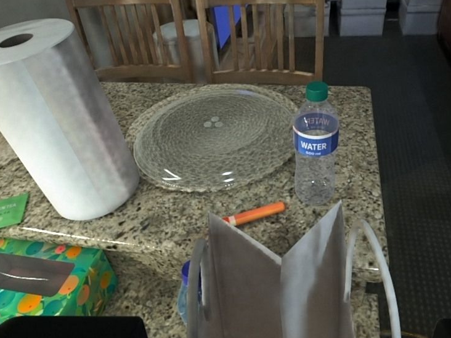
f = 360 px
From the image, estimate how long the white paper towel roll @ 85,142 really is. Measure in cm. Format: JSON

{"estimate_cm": 30.6}

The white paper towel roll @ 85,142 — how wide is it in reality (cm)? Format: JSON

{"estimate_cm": 14.7}

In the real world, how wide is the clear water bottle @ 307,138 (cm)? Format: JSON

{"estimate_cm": 5.9}

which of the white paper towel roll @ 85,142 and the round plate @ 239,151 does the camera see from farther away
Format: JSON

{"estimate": "round plate"}

